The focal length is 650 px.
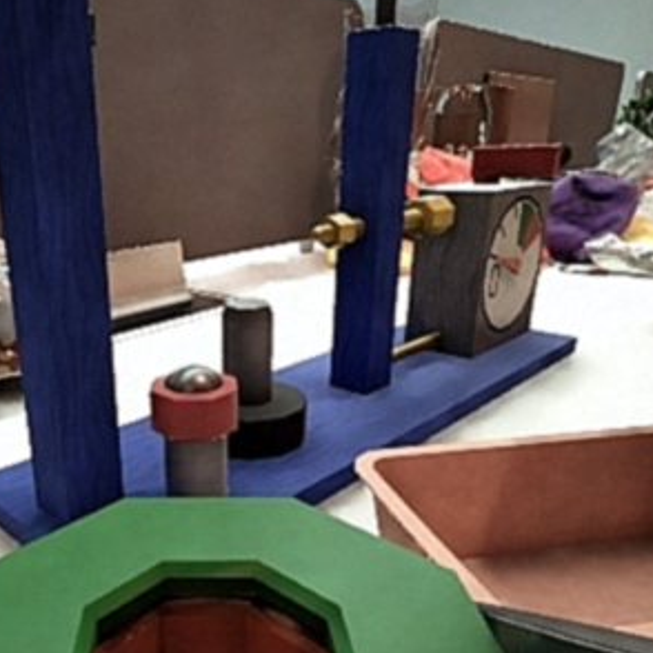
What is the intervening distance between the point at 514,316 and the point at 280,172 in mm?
489

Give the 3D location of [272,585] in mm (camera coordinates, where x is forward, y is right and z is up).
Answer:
(79, -7, -32)

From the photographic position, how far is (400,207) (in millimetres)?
376

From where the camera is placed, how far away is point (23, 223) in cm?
20.4

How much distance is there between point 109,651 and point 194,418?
15.6 cm

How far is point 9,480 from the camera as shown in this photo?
10.24 inches

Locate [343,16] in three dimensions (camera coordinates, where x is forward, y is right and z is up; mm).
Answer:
(960, 11, 421)

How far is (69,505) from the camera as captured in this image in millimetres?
225

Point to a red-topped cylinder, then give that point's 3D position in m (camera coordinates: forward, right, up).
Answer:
(176, 414), at (0.225, -0.054, -0.031)

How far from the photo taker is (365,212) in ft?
1.195

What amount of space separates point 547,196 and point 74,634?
490 millimetres

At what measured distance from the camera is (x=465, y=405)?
39.0 cm

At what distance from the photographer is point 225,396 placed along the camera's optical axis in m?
0.232

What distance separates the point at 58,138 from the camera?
200 mm
